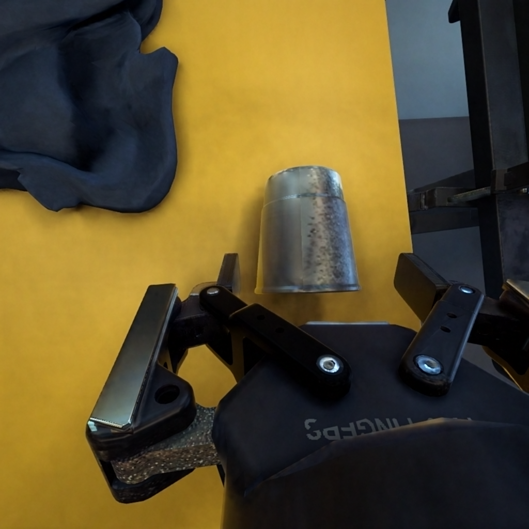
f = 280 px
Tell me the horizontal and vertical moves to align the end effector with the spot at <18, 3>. Left: 163 millimetres, then up: 131 millimetres.
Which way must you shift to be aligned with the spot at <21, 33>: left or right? Left.
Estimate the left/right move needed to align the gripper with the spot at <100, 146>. Left: 129 millimetres.
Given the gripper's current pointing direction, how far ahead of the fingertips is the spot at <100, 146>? 27 millimetres.
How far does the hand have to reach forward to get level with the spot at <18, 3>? 42 millimetres.
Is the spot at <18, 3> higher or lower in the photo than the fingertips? Higher.
